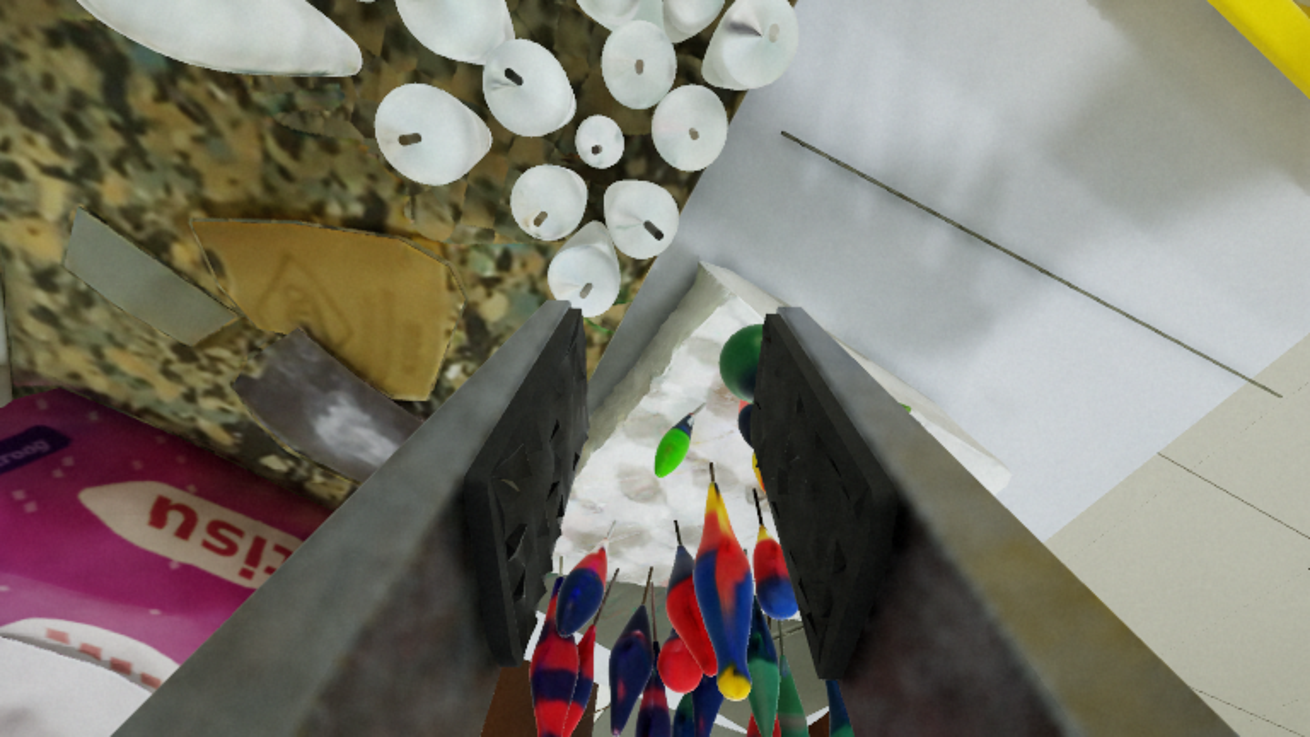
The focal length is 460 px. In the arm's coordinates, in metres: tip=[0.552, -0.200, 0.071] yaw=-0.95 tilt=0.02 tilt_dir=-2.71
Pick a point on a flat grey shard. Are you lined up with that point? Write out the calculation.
Flat grey shard: pixel (186, 302)
Going straight down, the gripper lands at: (670, 228)
Gap right in the image ≈ -0.181 m
Gap up in the image ≈ -0.022 m
Image right, in the arm's axes = (cos(yaw), sin(yaw)) = (cos(-0.95), sin(-0.95)) = (0.582, -0.813)
Image up, in the arm's axes = (-sin(yaw), cos(yaw)) = (0.813, 0.582)
Move = gap right × image right + gap up × image up = -0.181 × (0.582, -0.813) + (-0.022) × (0.813, 0.582) = (-0.123, 0.134) m
Goal = tip + move = (0.552, -0.200) + (-0.123, 0.134) = (0.429, -0.066) m
Length of the move = √((-0.123)² + 0.134²) = 0.182 m
Lined up (within 0.02 m)? 0.182 ≥ 0.02, so no
